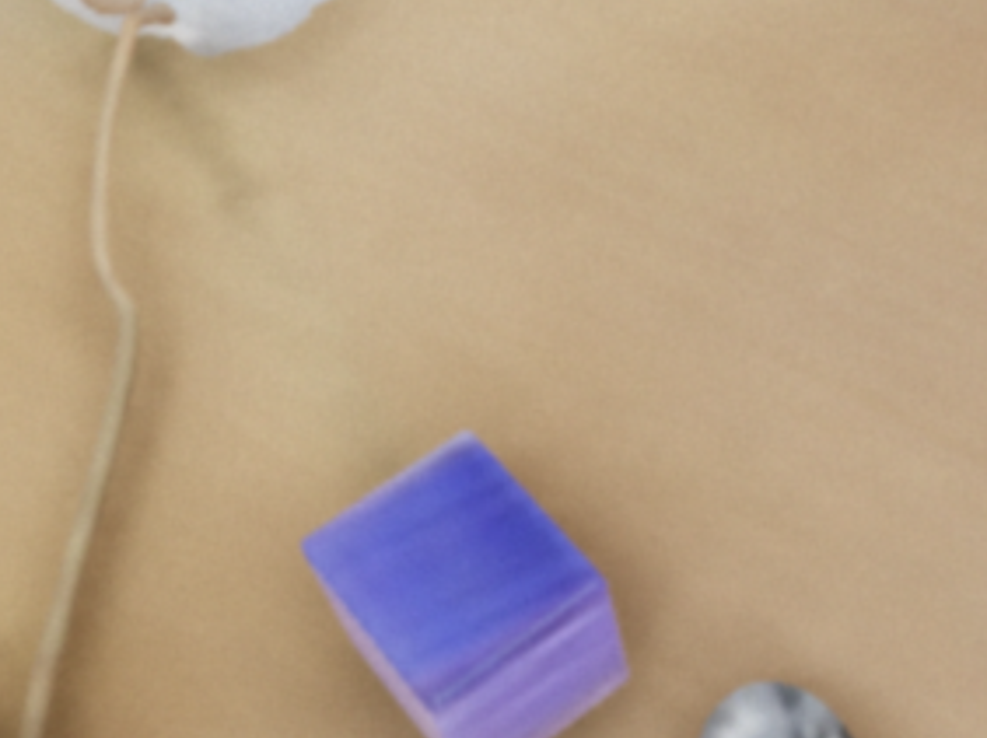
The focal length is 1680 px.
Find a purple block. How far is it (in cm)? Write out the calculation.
Position in the image: (463, 617)
Opposite edges: (382, 482), (565, 727)
Size in pixels = sqrt((565 - 382)**2 + (727 - 482)**2) = 306 px
Actual size ~ 4.1 cm
Distance from the camera = focal length * actual size / size in pixels = 1680 * 4.1 / 306 = 22.5 cm
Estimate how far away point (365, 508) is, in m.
0.216
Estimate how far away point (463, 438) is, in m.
0.221
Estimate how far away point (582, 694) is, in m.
0.224
